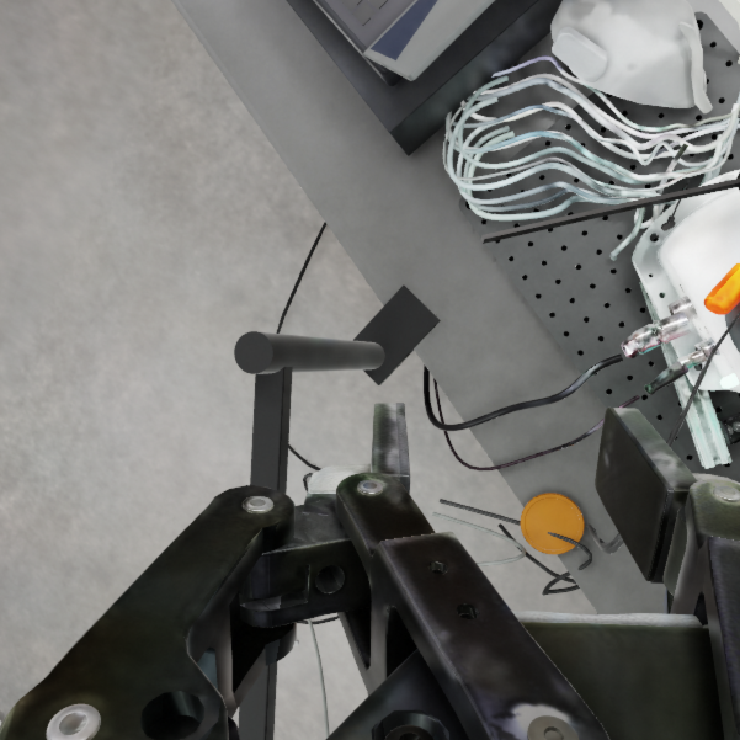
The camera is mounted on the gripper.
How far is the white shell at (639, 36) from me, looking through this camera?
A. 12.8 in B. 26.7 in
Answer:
B
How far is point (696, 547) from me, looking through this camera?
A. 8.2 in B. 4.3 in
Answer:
B
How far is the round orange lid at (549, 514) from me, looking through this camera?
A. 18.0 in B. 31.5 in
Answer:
B
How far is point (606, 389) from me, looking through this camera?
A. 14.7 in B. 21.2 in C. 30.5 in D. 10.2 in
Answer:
C
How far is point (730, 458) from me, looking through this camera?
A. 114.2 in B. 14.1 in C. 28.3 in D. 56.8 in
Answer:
C
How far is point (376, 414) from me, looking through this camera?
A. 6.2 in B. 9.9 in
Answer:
A
